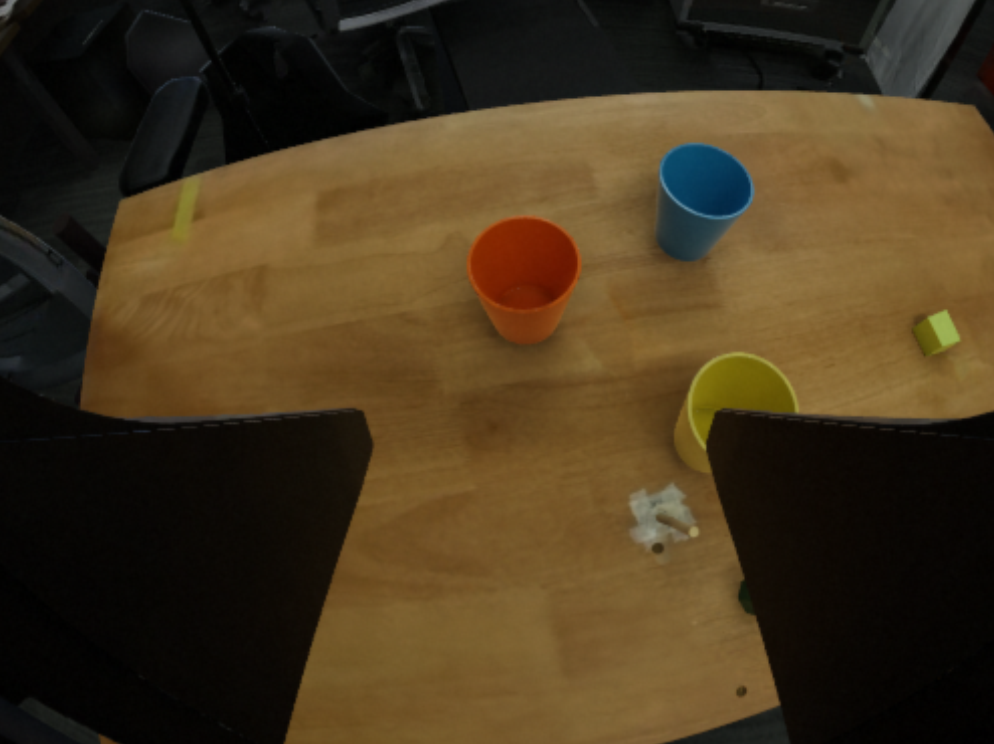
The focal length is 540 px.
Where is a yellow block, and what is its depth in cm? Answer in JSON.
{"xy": [942, 330], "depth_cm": 40.9}
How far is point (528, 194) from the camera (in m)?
0.483
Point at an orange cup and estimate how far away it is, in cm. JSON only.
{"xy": [504, 274], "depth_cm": 42.0}
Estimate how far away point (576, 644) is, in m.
0.339
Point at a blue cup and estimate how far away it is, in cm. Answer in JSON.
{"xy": [689, 228], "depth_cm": 39.9}
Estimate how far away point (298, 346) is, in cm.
42.2
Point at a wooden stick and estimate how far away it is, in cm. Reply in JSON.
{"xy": [652, 511], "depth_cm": 37.1}
